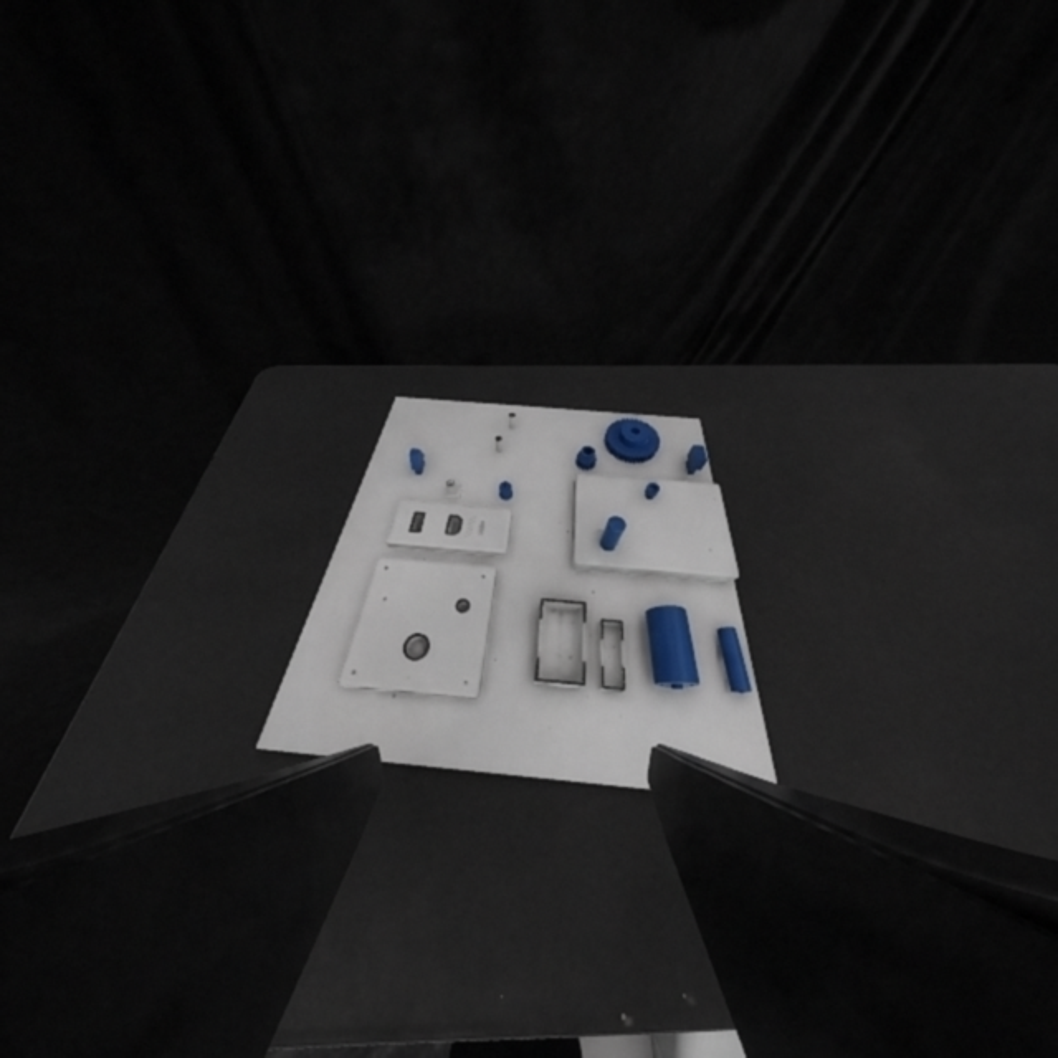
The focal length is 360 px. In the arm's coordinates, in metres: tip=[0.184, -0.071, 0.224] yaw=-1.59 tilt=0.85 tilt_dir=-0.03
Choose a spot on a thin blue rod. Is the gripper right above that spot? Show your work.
Thin blue rod: at (733, 671)
Going straight down, the gripper lands at: (520, 741)
Offset right in the picture ≈ 0.169 m
Offset up in the picture ≈ 0.048 m
Picture right, in the arm's axes = (cos(yaw), sin(yaw)) = (cos(-1.59), sin(-1.59)) = (-0.019, -1.000)
Picture up, in the arm's axes = (-sin(yaw), cos(yaw)) = (1.000, -0.019)
Move = offset right × picture right + offset up × picture up = 0.169 × (-0.019, -1.000) + 0.048 × (1.000, -0.019) = (0.045, -0.170) m
Goal = tip + move = (0.184, -0.071) + (0.045, -0.170) = (0.229, -0.241) m
Length of the move = √(0.045² + (-0.170)²) = 0.176 m
Lined up (within 0.02 m)? 0.176 ≥ 0.02, so no
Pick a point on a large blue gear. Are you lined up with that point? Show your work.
Large blue gear: at (625, 440)
Going straight down, the gripper lands at: (520, 741)
Offset right in the picture ≈ 0.114 m
Offset up in the picture ≈ 0.290 m
Picture right, in the arm's axes = (cos(yaw), sin(yaw)) = (cos(-1.59), sin(-1.59)) = (-0.019, -1.000)
Picture up, in the arm's axes = (-sin(yaw), cos(yaw)) = (1.000, -0.019)
Move = offset right × picture right + offset up × picture up = 0.114 × (-0.019, -1.000) + 0.290 × (1.000, -0.019) = (0.288, -0.120) m
Goal = tip + move = (0.184, -0.071) + (0.288, -0.120) = (0.472, -0.191) m
Length of the move = √(0.288² + (-0.120)²) = 0.312 m
Lined up (within 0.02 m)? 0.312 ≥ 0.02, so no
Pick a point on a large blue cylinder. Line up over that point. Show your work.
Large blue cylinder: at (681, 663)
Going straight down, the gripper lands at: (520, 741)
Offset right in the picture ≈ 0.121 m
Offset up in the picture ≈ 0.050 m
Picture right, in the arm's axes = (cos(yaw), sin(yaw)) = (cos(-1.59), sin(-1.59)) = (-0.019, -1.000)
Picture up, in the arm's axes = (-sin(yaw), cos(yaw)) = (1.000, -0.019)
Move = offset right × picture right + offset up × picture up = 0.121 × (-0.019, -1.000) + 0.050 × (1.000, -0.019) = (0.048, -0.122) m
Goal = tip + move = (0.184, -0.071) + (0.048, -0.122) = (0.232, -0.193) m
Length of the move = √(0.048² + (-0.122)²) = 0.131 m
Lined up to begin with (within 0.02 m)? 0.131 ≥ 0.02, so no
